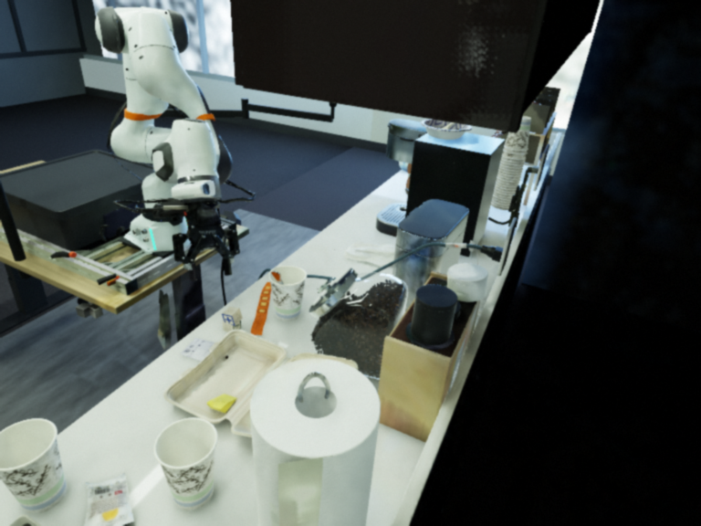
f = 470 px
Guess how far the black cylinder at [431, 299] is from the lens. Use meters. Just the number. 0.758
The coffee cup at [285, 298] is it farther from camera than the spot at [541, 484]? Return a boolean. False
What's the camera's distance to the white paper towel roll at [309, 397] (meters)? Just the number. 0.519
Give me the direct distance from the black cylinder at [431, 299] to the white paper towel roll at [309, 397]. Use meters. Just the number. 0.310
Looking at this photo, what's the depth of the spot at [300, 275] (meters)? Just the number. 1.134
